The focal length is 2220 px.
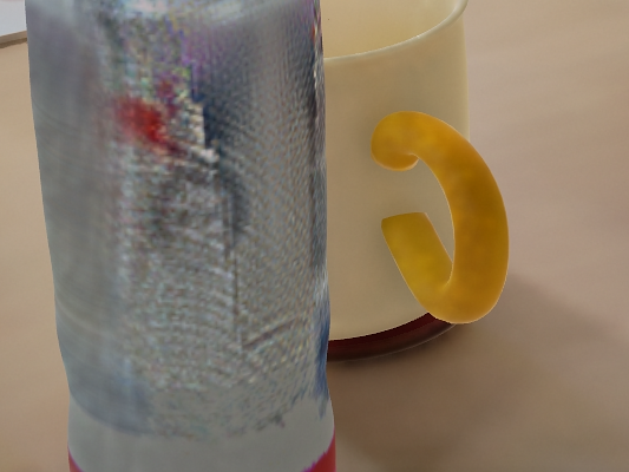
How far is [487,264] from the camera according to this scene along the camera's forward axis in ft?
1.821

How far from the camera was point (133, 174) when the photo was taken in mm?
466

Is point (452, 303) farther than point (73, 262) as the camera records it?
Yes

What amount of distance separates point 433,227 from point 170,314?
0.136 m

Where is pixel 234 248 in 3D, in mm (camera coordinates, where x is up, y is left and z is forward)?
(-3, 17, 476)

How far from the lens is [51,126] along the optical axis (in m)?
0.474

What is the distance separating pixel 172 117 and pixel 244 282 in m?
0.043

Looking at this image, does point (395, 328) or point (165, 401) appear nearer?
point (165, 401)

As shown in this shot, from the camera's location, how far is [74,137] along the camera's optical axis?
46.9 centimetres

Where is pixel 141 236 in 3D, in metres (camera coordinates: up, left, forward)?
(0.000, 0.037, 0.473)

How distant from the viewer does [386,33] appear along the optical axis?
0.660m

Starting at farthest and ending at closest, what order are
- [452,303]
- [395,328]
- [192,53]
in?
[395,328] → [452,303] → [192,53]

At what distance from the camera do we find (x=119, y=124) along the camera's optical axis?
1.513 feet

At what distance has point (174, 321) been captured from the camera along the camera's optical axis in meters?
0.482

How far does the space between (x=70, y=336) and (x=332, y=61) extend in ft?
0.377

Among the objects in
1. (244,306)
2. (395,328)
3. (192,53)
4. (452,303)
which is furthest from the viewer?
(395,328)

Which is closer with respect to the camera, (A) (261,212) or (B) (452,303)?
(A) (261,212)

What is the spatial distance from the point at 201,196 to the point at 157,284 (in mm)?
24

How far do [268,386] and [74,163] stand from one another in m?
0.068

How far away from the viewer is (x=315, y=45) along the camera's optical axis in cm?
47.6

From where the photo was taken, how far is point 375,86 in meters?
0.582

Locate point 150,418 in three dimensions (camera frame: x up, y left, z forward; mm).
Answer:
(-41, 37, 496)

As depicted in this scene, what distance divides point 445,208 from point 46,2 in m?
0.183
